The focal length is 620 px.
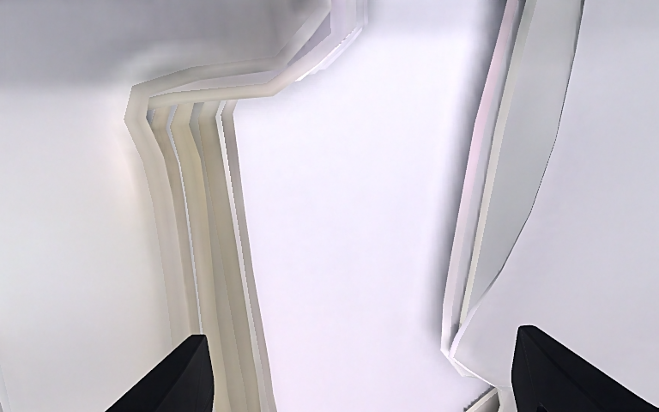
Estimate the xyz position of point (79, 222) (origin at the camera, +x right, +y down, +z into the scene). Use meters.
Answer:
(-0.096, 0.006, 0.237)

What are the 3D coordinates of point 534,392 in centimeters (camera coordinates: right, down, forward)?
(3.6, 3.3, 10.8)

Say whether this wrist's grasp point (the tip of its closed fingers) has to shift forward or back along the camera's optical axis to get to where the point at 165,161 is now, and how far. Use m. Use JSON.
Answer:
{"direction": "forward", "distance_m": 0.111}

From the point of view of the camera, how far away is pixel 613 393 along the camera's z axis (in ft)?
0.283

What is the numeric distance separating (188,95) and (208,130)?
0.025 metres

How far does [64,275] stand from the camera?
0.824 ft

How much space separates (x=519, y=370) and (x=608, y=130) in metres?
0.134

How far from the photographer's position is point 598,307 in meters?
0.255

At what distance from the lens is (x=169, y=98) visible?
0.211 m

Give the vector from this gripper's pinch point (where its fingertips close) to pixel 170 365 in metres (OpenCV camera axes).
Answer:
(-0.032, -0.003, -0.019)

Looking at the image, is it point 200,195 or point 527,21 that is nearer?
point 527,21

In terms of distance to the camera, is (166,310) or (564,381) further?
(166,310)

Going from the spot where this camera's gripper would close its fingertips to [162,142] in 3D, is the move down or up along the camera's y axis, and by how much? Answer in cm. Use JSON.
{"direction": "up", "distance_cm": 5.2}

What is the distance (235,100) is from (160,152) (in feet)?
0.111

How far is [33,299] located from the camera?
0.846 ft

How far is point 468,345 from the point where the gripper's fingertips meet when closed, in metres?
0.159

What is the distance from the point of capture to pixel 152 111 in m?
0.217

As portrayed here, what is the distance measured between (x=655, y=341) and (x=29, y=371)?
27.6 centimetres

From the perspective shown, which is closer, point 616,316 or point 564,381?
point 564,381

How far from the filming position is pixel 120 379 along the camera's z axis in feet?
0.905

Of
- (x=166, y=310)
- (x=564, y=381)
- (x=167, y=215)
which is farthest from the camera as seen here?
(x=166, y=310)

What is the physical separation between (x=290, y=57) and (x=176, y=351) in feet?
0.405

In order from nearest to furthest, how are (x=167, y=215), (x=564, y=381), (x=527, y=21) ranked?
(x=564, y=381) < (x=527, y=21) < (x=167, y=215)

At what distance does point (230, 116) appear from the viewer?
9.29 inches

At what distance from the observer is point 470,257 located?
0.827ft

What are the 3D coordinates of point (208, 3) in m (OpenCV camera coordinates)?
(-0.038, -0.063, 0.192)

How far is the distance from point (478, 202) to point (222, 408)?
16.3 cm
